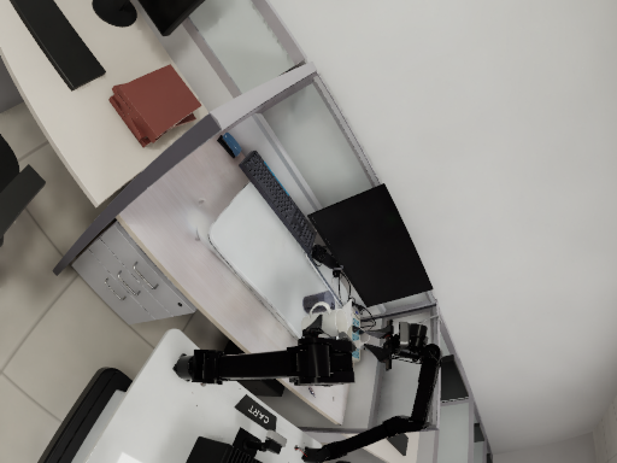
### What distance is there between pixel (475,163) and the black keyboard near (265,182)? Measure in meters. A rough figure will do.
Close to 0.78 m.

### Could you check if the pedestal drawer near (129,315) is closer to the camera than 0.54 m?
no

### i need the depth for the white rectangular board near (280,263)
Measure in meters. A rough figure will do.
Roughly 1.09 m.

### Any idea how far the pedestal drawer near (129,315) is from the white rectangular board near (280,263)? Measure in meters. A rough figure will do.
~0.72 m

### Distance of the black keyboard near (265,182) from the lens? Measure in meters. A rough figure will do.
It's 1.12 m away.

